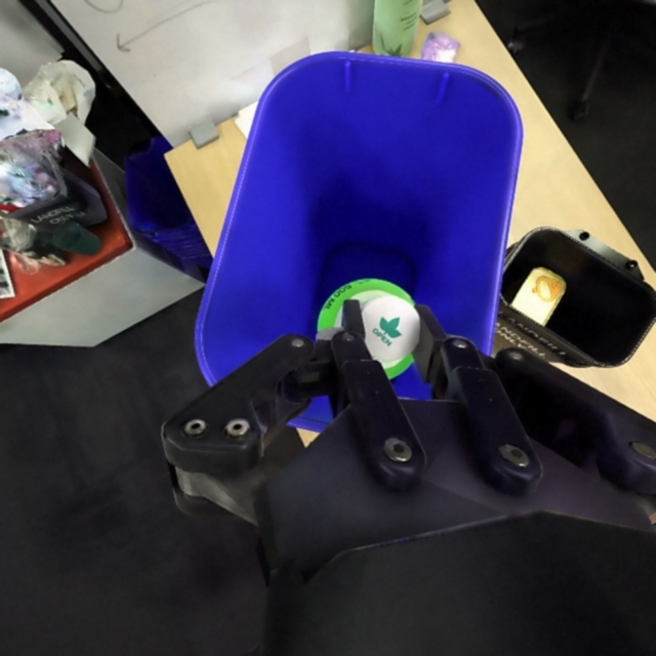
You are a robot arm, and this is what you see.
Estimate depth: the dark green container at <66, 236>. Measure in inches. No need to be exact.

Around 35in.

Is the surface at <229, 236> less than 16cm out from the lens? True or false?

false

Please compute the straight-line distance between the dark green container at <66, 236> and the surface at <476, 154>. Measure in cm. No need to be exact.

About 99cm apart.

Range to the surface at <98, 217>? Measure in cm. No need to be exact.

Its depth is about 89cm.

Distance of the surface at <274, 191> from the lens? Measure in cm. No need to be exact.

It's about 32cm away.

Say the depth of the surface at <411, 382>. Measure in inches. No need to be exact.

Estimated at 16in.

